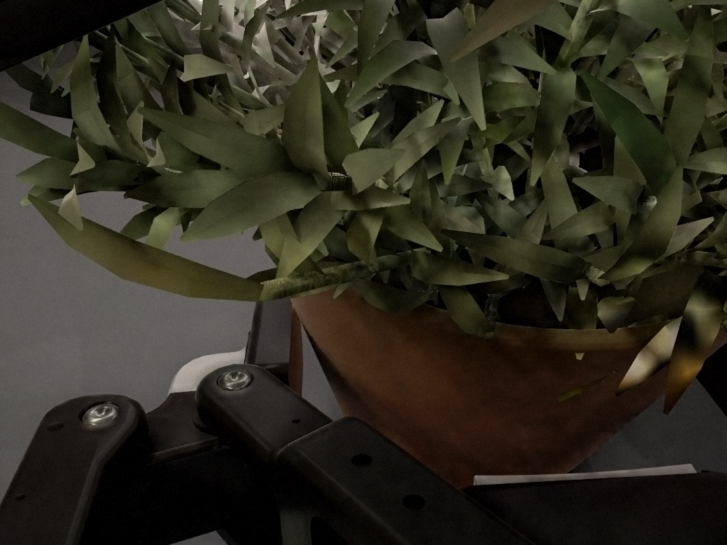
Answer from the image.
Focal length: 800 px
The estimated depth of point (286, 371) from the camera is 12.4 centimeters.
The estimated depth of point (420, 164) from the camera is 8.8 centimeters.
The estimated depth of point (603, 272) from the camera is 7.7 centimeters.
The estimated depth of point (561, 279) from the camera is 7.7 centimeters.
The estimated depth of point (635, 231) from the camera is 7.9 centimeters.
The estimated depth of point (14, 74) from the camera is 9.0 centimeters.
